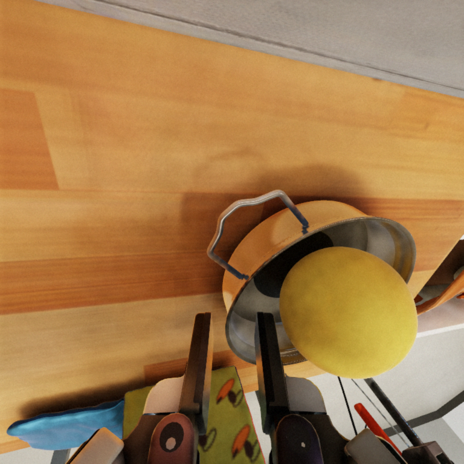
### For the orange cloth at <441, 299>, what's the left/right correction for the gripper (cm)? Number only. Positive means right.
22.1

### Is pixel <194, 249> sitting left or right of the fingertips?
left

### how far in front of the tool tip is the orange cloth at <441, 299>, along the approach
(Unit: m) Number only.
0.101

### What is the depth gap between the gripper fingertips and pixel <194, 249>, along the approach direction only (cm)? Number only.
2.1

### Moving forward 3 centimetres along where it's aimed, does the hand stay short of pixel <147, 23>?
no

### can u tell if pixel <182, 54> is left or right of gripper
left

